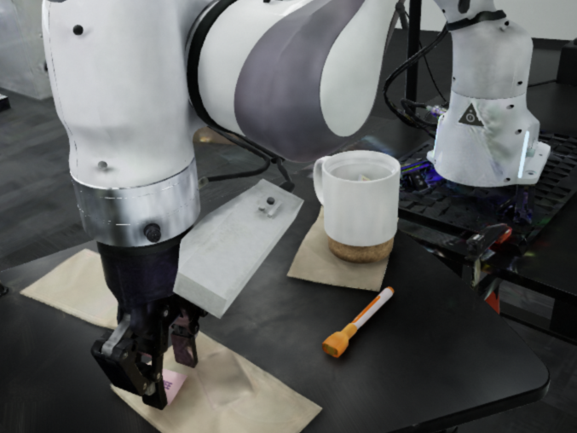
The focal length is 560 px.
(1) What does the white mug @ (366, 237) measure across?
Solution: I'd say 8.4 cm.
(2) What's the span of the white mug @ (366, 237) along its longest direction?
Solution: Estimated 13.6 cm.
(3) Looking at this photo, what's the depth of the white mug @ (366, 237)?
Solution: Around 64.0 cm.
